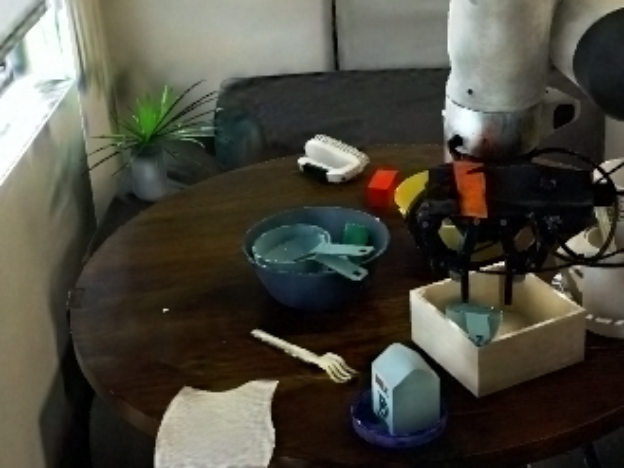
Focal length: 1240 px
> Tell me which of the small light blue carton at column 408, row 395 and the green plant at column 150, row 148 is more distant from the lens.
the green plant
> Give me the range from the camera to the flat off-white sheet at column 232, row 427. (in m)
about 1.24 meters
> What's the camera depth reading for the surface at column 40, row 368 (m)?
about 2.56 meters
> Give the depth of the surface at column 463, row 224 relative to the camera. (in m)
about 1.17 meters
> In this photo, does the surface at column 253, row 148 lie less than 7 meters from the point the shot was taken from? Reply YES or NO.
YES
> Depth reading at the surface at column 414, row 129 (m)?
about 2.93 meters
